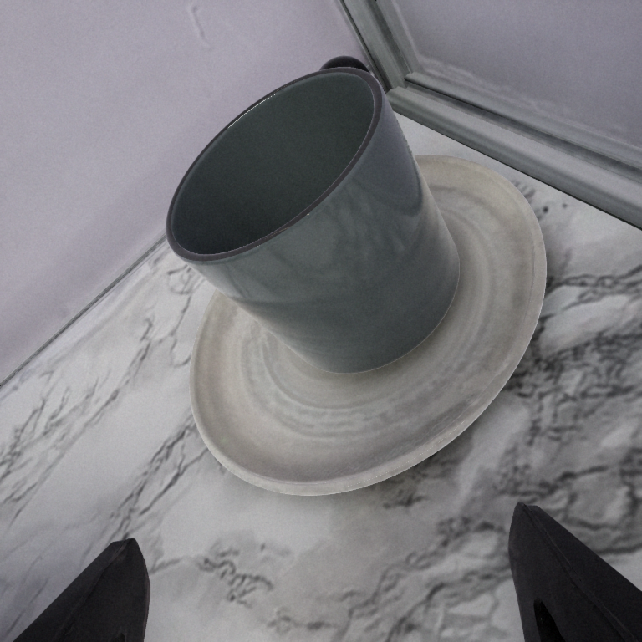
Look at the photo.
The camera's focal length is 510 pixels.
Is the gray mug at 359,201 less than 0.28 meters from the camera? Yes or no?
yes

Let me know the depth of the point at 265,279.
roughly 17.1 centimeters

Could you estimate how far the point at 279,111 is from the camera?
roughly 22.1 centimeters

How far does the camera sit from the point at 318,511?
roughly 21.0 centimeters

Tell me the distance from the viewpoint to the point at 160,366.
roughly 32.6 centimeters

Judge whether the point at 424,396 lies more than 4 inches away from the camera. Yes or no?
yes

